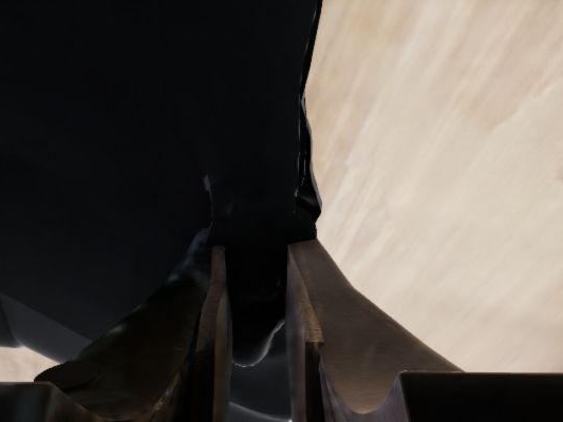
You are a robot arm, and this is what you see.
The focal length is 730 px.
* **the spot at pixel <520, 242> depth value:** 23.5 centimetres
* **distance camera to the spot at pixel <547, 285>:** 25.2 centimetres
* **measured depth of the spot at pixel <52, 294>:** 19.1 centimetres
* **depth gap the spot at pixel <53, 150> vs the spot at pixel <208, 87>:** 2.9 centimetres
